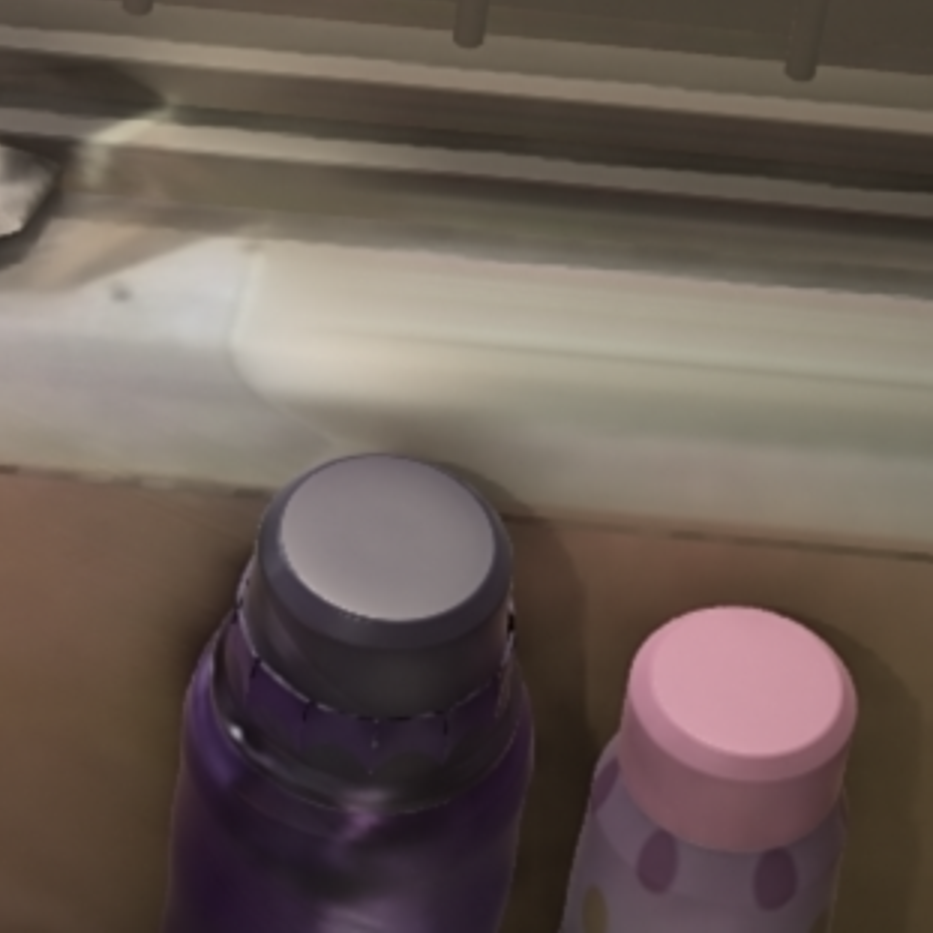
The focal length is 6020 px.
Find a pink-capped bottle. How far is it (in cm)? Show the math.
Pixel: (748, 847)
Edges: (600, 760), (848, 804)
Span in the image = sqrt((848 - 600)^2 + (804 - 760)^2) = 252 px
Physical span ≈ 6.9 cm
Depth = focal length * physical span / span in the image = 6020 * 6.9 / 252 = 164.8 cm
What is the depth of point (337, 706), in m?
1.612
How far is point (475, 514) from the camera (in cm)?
162.2
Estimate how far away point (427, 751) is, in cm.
162.2
